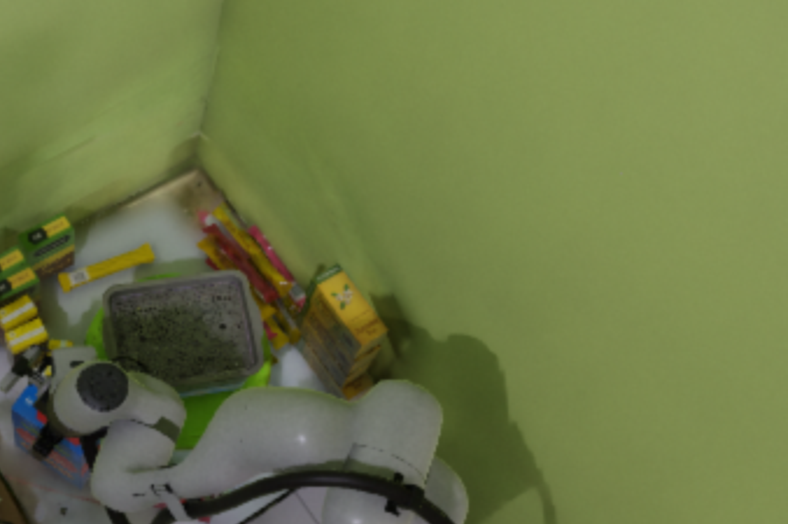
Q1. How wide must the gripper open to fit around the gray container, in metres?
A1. It's about 0.18 metres across.

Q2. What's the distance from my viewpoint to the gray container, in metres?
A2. I'd estimate 2.42 metres.

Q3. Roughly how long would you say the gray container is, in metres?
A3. It comes to about 0.26 metres.

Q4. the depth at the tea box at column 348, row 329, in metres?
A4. It's 2.40 metres away.

